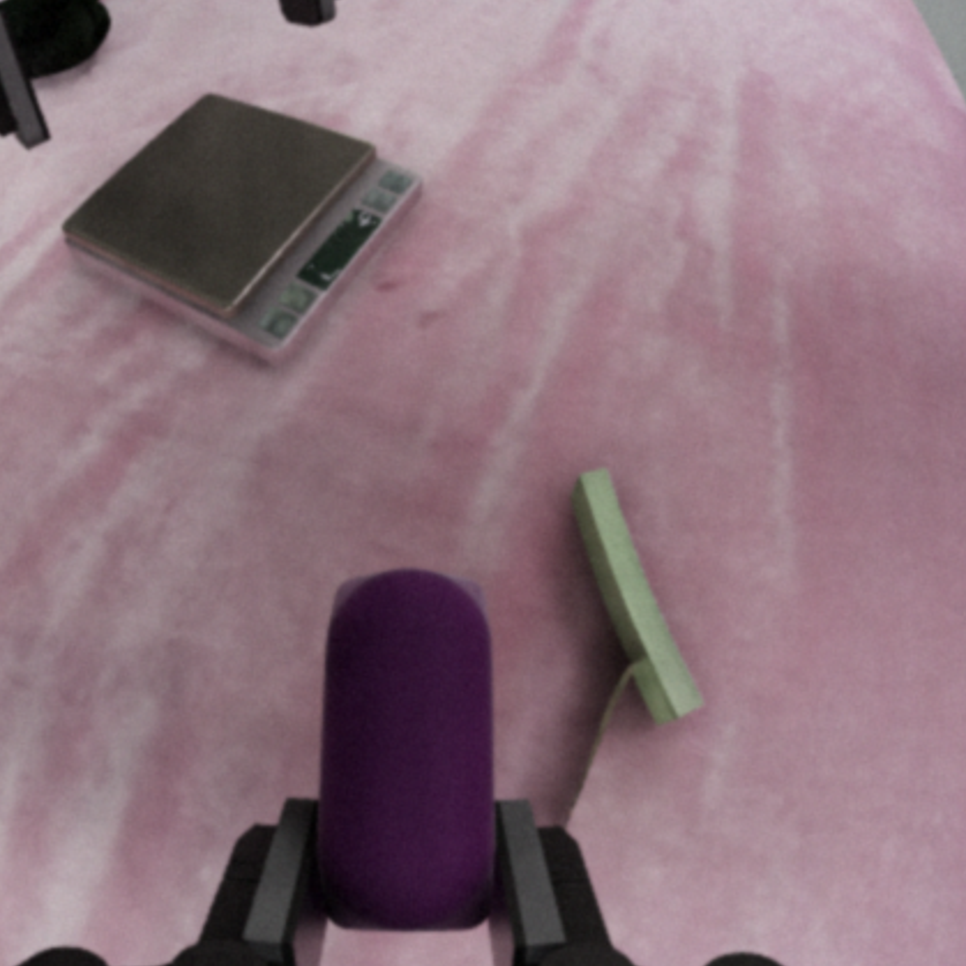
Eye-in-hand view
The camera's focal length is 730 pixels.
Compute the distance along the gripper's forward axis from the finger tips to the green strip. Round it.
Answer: Approximately 0.08 meters
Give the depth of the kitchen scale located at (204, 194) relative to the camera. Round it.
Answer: Approximately 0.27 meters
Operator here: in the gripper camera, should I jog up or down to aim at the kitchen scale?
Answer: Up
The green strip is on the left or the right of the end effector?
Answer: Right
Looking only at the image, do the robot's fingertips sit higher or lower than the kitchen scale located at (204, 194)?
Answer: Lower
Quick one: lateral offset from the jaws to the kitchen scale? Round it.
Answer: 0.08 meters left
